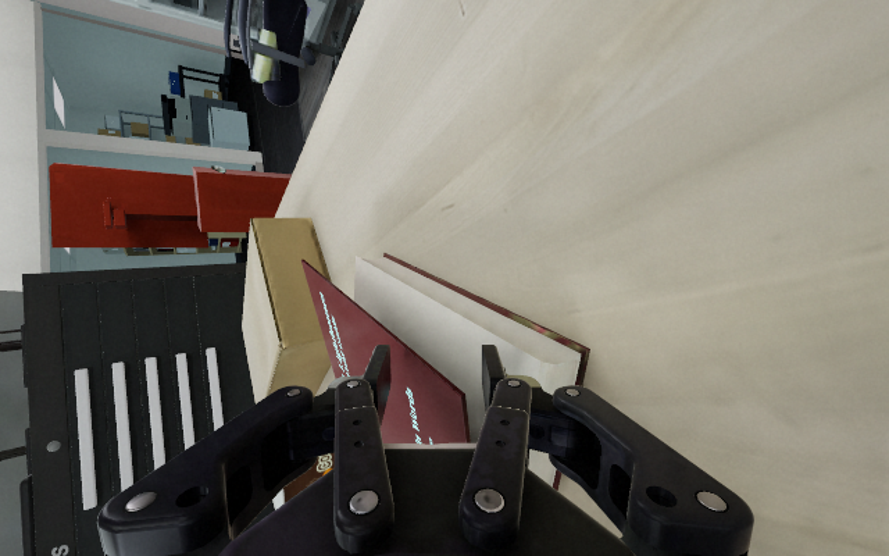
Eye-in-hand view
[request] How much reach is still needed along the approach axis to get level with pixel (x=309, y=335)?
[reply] Approx. 0.278 m.
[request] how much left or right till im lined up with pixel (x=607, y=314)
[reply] Right: 0.087 m.
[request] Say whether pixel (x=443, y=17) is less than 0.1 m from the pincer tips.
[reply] No.
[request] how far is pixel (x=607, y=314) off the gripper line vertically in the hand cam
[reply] Up: 0.020 m.
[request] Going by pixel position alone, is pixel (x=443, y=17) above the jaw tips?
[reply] Yes.
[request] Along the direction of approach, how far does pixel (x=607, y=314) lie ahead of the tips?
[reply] Approx. 0.014 m.
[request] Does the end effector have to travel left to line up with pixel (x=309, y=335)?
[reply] Yes.
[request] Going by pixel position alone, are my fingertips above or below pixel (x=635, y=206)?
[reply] Below.
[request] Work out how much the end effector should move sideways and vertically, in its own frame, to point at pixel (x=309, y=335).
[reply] Left: 0.170 m and down: 0.091 m.
